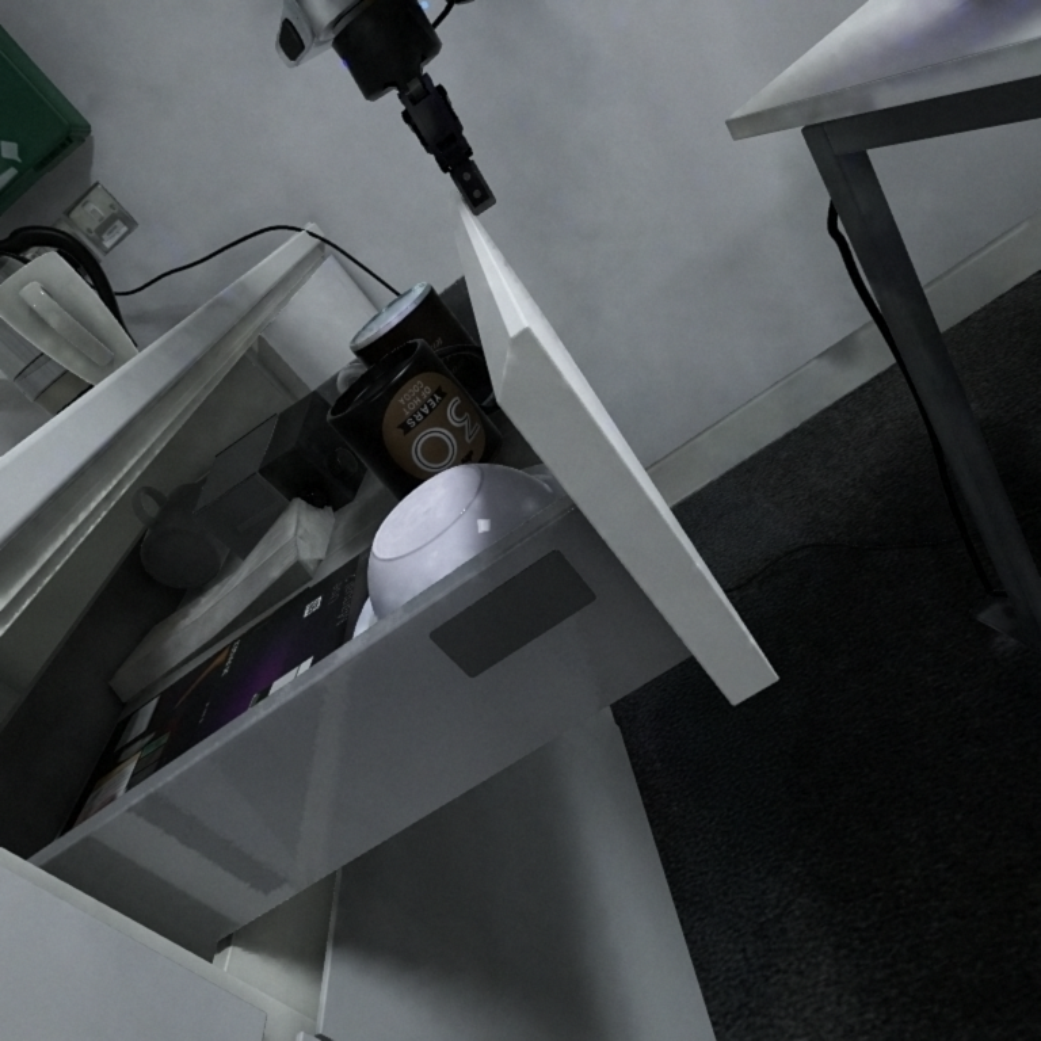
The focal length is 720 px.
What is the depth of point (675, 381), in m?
1.470
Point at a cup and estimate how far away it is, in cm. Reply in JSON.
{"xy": [175, 533], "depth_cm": 69.3}
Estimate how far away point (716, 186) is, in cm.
130.2
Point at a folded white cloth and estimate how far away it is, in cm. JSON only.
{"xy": [161, 655], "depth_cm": 58.6}
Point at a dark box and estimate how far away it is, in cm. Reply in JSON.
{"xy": [232, 483], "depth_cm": 63.6}
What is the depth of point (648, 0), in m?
1.160
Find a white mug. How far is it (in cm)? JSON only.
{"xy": [34, 296], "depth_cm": 56.1}
